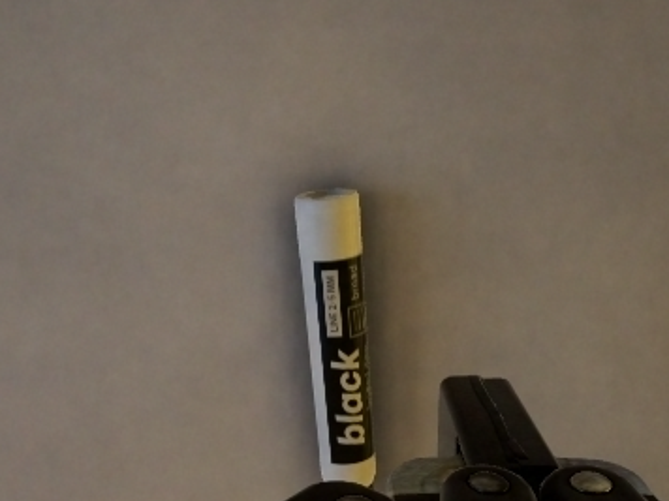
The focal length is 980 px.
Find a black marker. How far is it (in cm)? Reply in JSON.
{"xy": [320, 235], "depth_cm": 27.7}
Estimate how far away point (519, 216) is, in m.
0.293
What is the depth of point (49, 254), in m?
0.297
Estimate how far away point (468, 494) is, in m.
0.123
